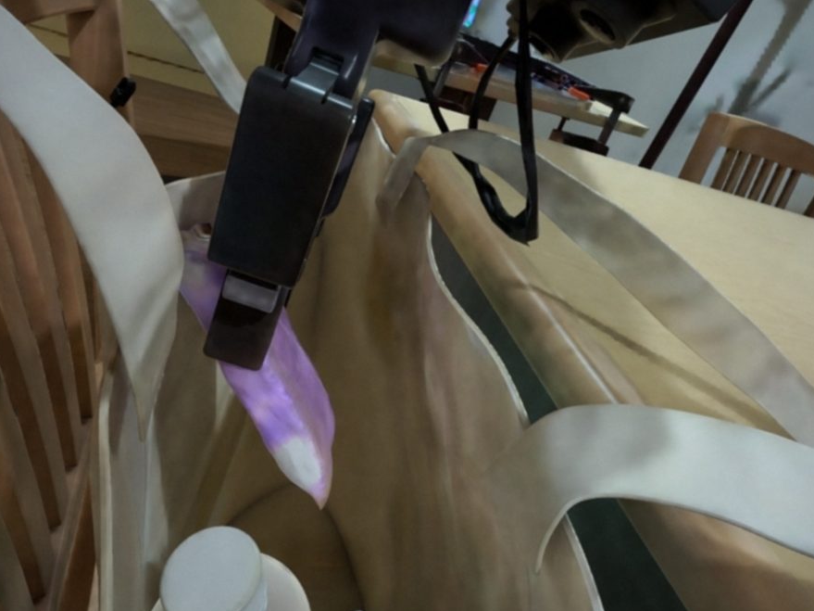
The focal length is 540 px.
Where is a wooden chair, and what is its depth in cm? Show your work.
Location: (725, 126)
Opposite edges: (758, 199), (778, 129)
Size in the image = sqrt((778 - 758)^2 + (199 - 129)^2) = 73 px
Physical size ≈ 15.3 cm
Distance from the camera = focal length * physical size / size in the image = 540 * 15.3 / 73 = 113.2 cm
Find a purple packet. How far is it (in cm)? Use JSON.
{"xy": [292, 408], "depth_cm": 20.3}
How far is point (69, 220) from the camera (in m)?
0.114
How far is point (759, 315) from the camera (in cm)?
42.1
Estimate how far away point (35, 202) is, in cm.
151.6
